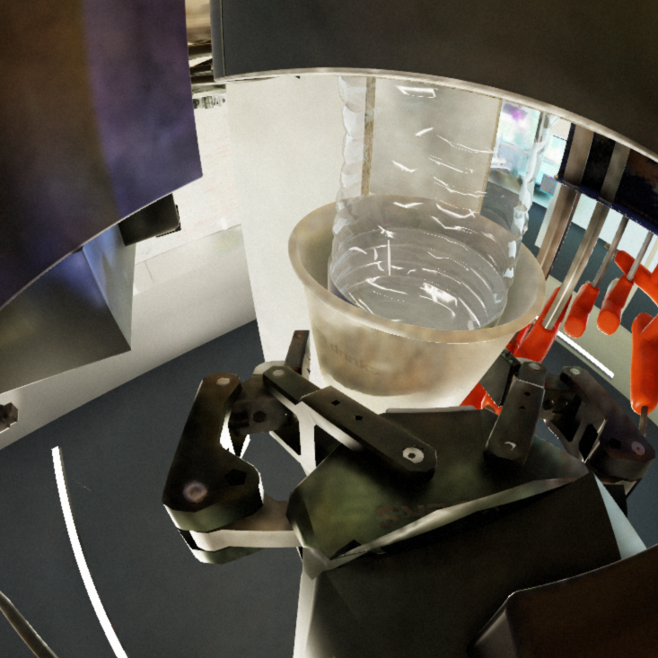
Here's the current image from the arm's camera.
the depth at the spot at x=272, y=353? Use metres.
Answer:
0.744 m
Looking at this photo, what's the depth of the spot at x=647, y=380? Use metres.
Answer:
0.108 m
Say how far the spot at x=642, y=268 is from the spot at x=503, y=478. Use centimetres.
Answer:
22.0 cm
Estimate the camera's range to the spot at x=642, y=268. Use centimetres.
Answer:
15.6 cm
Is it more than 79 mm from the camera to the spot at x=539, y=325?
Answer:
yes
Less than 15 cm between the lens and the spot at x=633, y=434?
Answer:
yes
